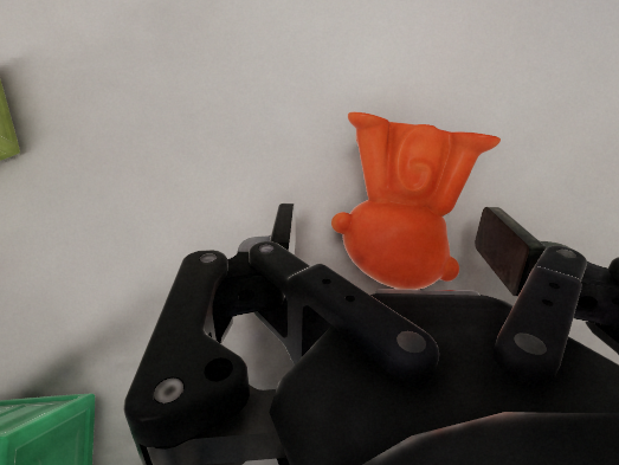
| viewer distance to the orange toy seen at (400, 156) | 15.3 cm |
| point-to-point distance the surface at (206, 428)–the orange toy seen at (400, 156) | 12.5 cm |
| depth reading for the surface at (171, 321) | 8.6 cm |
| distance from the surface at (503, 55) to the surface at (513, 64) | 0.8 cm |
| the surface at (513, 64) z distance from camera | 20.7 cm |
| the surface at (296, 452) vs the surface at (503, 55) nearer | the surface at (296, 452) |
| the surface at (175, 148) camera distance | 19.4 cm |
| the surface at (296, 452) to the surface at (233, 368) dist | 2.0 cm |
